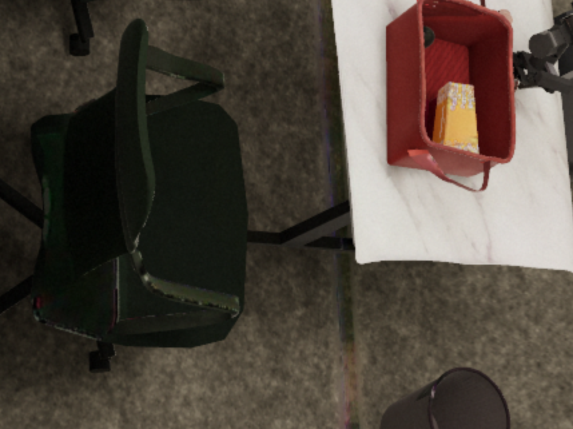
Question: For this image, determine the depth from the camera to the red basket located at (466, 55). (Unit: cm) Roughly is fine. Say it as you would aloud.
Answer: four hundred seventy-one centimetres

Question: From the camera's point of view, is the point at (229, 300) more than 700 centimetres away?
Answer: nope

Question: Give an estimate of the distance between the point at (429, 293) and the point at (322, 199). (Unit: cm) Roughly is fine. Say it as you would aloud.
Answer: forty centimetres

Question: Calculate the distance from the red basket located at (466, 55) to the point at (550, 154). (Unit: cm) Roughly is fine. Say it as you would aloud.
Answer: thirty-two centimetres

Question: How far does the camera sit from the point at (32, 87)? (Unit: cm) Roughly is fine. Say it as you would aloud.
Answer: four hundred ninety-two centimetres

